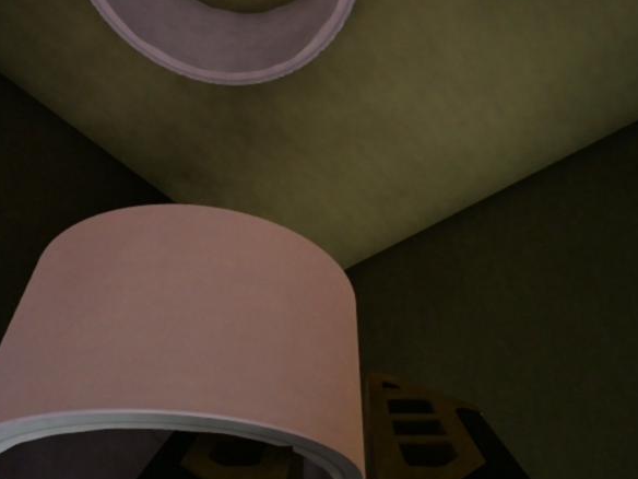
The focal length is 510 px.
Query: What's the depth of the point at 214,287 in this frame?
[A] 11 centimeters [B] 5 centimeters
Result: A
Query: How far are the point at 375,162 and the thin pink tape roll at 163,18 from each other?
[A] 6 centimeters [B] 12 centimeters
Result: B
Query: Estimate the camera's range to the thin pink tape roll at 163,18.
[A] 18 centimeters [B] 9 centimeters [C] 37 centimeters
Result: A
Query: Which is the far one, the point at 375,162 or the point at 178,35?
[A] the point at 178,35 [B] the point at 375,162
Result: B
